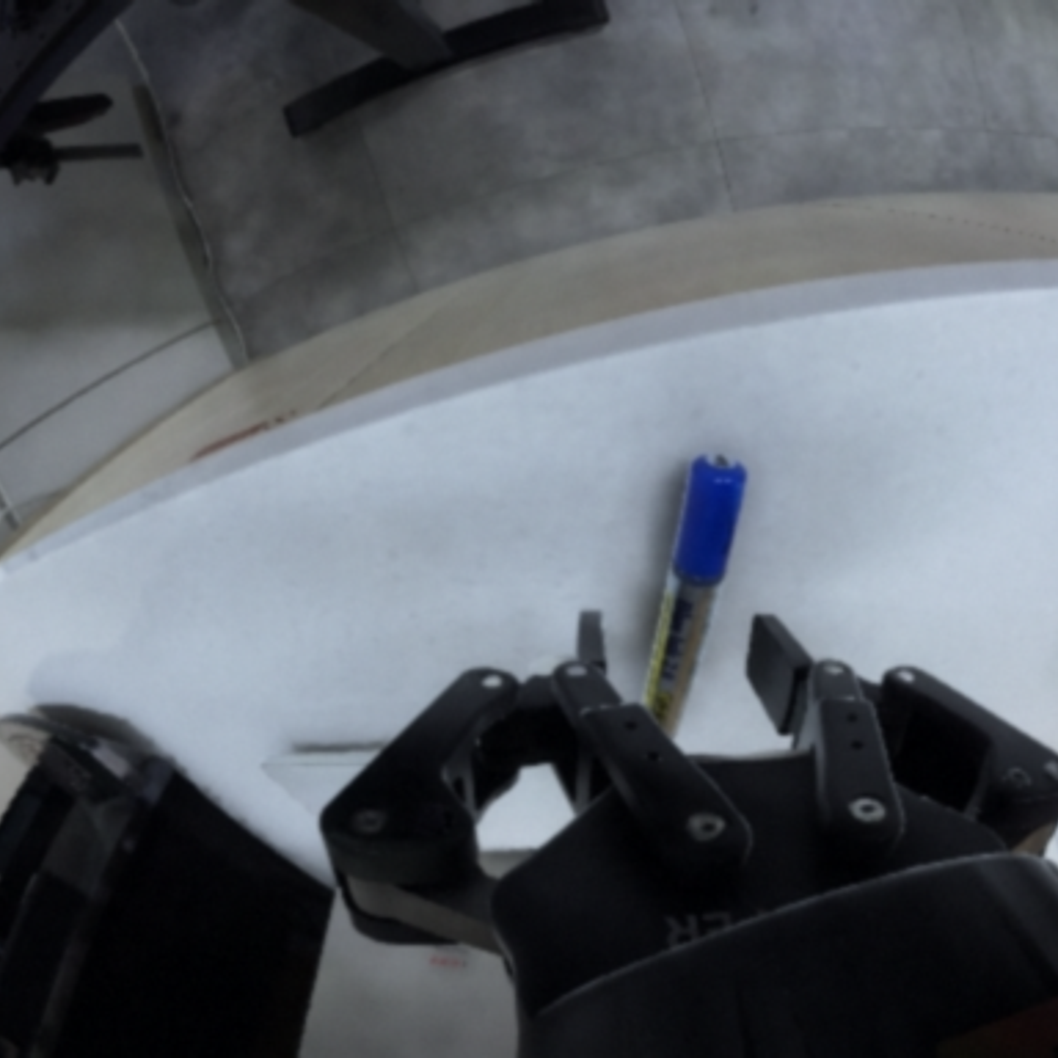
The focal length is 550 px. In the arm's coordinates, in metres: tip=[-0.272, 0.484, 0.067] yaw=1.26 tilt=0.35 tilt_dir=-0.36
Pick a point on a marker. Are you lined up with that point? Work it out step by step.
Marker: at (679, 613)
Going straight down, the gripper lands at: (670, 614)
Gap right in the picture ≈ 0.002 m
Gap up in the picture ≈ 0.003 m
Picture right, in the arm's axes = (cos(yaw), sin(yaw)) = (cos(1.26), sin(1.26)) = (0.306, 0.952)
Picture up, in the arm's axes = (-sin(yaw), cos(yaw)) = (-0.952, 0.306)
Move = gap right * picture right + gap up * picture up = 0.002 * (0.306, 0.952) + 0.003 * (-0.952, 0.306) = (-0.002, 0.003) m
Target = tip + move = (-0.272, 0.484) + (-0.002, 0.003) = (-0.274, 0.487) m
Length of the move = sqrt((-0.002)^2 + 0.003^2) = 0.004 m
Lined up (within 0.02 m)? 0.004 < 0.02, so yes
